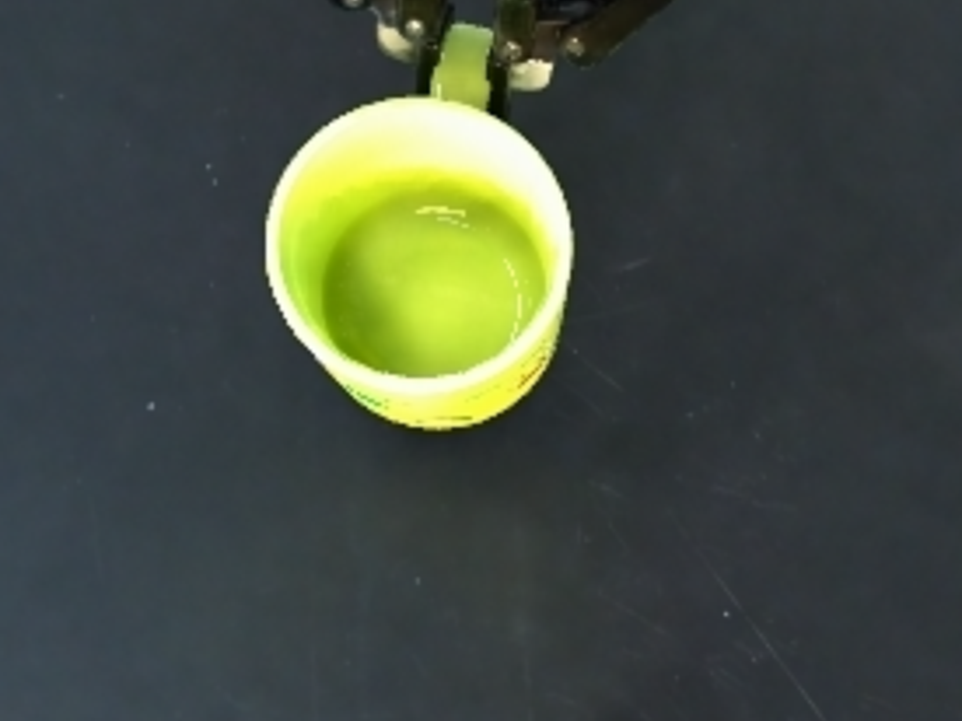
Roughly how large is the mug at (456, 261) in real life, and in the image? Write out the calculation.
Actual span ~ 9.9 cm
Edges: (340, 115), (542, 370)
Span in the image = sqrt((542 - 340)**2 + (370 - 115)**2) = 325 px
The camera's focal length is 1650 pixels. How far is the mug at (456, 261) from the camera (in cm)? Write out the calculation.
Distance from the camera = focal length * actual span / span in the image = 1650 * 9.9 / 325 = 50.3 cm
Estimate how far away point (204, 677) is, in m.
0.516
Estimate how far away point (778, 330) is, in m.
0.626
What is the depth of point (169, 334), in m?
0.578
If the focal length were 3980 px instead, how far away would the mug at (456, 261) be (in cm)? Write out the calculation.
Distance from the camera = focal length * actual span / span in the image = 3980 * 9.9 / 325 = 121.2 cm
